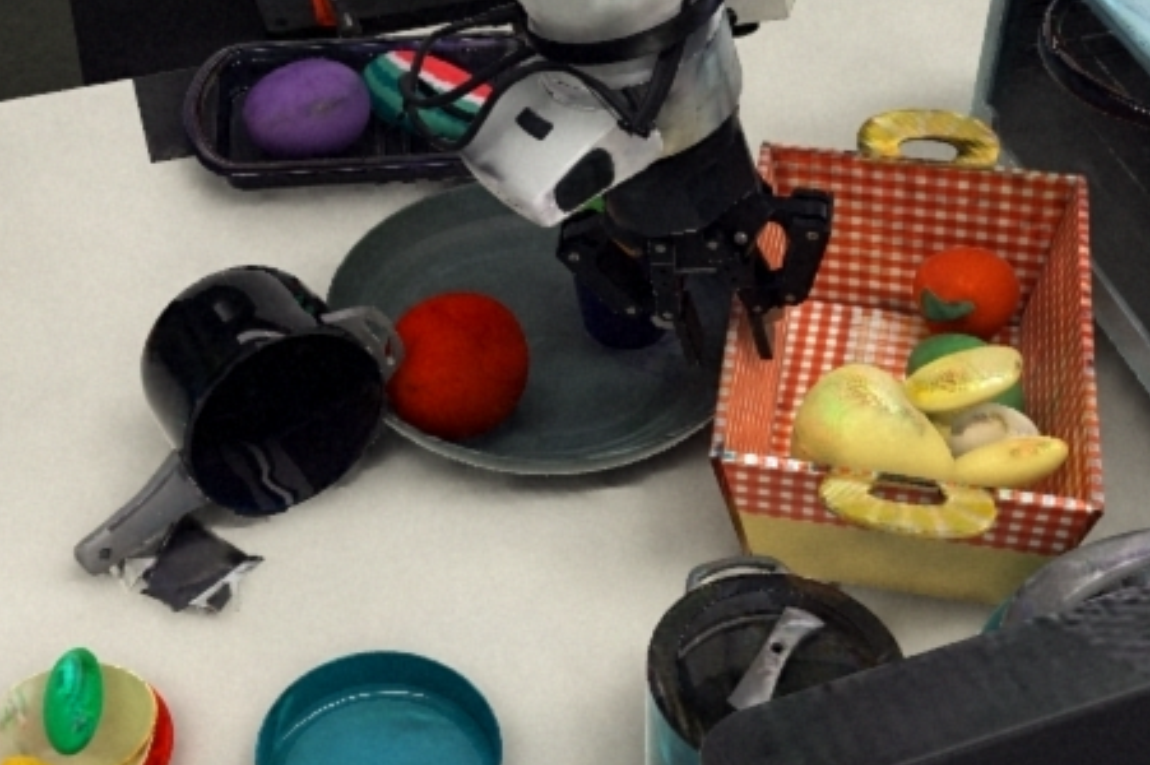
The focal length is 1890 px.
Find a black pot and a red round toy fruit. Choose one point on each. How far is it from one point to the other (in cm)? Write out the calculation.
Black pot: at (312, 371), depth ≈ 106.4 cm
Red round toy fruit: at (470, 371), depth ≈ 100.3 cm
Gap in the image plane ≈ 8.8 cm
Depth gap = 106.4 − 100.3 = 6.1 cm
Straight-line distance = √(gap in the image plane² + depth gap²) = √(8.8² + 6.1²) = 10.7 cm
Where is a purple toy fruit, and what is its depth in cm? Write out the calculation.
Position in the image: (335, 108)
Edge pixels: (242, 109), (369, 109)
Span in the image = 369 − 242 = 127 px
True span ≈ 8.2 cm
Depth = focal length × true span / span in the image = 1890 × 8.2 / 127 = 122.0 cm
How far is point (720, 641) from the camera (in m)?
0.83
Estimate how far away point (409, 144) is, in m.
1.26
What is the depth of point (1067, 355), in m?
0.98
